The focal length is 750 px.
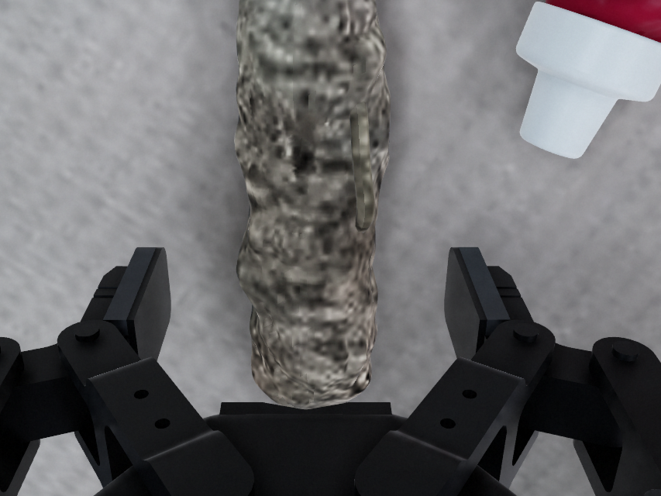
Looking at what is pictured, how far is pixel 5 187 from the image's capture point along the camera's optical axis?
0.240m

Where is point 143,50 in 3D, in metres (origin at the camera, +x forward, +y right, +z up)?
(0.225, -0.057, 0.060)

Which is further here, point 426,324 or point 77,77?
point 426,324

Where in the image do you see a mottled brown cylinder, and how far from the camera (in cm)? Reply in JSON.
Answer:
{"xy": [339, 53], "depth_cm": 18.8}

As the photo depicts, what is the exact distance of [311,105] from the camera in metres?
0.192

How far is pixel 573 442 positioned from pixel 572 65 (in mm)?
93

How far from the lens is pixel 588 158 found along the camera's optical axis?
0.788ft

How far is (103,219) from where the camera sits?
0.245 m

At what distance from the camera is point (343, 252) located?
0.205 meters

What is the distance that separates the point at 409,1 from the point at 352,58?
44 mm

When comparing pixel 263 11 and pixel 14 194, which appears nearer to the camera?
pixel 263 11

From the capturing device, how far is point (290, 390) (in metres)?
0.227

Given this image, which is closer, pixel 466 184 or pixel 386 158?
pixel 386 158

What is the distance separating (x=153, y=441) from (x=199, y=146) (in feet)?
0.445

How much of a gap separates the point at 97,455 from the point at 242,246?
8.4cm

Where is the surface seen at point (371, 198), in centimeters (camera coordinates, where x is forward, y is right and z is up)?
(20.0, 1.1, 1.3)

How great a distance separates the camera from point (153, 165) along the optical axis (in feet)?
0.781

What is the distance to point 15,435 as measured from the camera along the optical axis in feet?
0.488
